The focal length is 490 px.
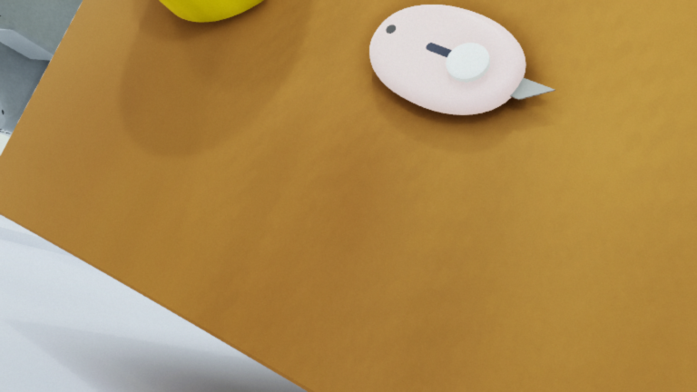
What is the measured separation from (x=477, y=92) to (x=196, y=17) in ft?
0.488

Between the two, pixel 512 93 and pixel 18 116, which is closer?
pixel 512 93

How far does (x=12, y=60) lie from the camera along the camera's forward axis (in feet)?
3.616

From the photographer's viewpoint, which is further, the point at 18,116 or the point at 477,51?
the point at 18,116

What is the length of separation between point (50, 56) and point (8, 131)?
9.58 inches

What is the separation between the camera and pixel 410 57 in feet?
0.541

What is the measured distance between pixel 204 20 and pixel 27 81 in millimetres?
1124

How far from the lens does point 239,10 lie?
0.224 meters

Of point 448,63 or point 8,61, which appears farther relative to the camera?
point 8,61

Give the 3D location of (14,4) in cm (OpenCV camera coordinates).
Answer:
(-62.6, -36.0, 92.4)

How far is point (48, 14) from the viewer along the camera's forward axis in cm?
97.6

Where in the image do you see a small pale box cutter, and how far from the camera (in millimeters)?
[486, 65], 149 millimeters

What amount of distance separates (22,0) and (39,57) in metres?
0.154

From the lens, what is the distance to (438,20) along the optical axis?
6.50 inches

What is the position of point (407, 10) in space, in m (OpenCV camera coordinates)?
(0.021, -0.065, 0.173)

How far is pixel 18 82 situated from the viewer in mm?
1112

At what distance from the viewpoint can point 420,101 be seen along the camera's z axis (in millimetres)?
160

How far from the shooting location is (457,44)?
15.9cm
